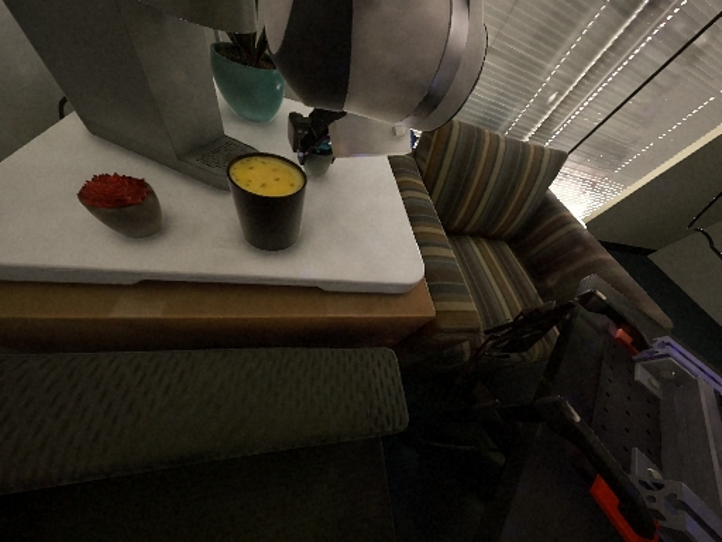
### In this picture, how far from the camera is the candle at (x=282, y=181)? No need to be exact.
11 inches

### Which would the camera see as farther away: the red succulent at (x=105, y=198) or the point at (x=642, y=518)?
the red succulent at (x=105, y=198)

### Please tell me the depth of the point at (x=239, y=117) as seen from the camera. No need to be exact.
19 inches

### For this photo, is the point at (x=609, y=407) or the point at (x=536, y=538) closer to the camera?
the point at (x=536, y=538)

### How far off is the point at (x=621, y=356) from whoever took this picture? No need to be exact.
12 inches

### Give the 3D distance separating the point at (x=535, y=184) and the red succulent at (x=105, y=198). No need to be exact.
45 inches

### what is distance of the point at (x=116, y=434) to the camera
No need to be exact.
8 inches

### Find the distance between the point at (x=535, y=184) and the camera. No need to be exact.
32 inches

